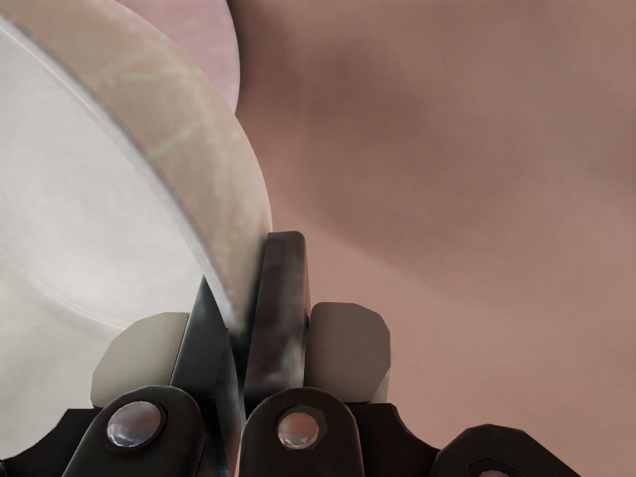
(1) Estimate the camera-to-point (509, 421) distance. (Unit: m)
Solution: 0.240 m
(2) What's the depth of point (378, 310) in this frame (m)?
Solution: 0.227 m
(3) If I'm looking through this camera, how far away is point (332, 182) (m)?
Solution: 0.199 m
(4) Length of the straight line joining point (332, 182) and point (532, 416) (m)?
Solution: 0.153 m
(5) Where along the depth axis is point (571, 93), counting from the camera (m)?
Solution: 0.157 m
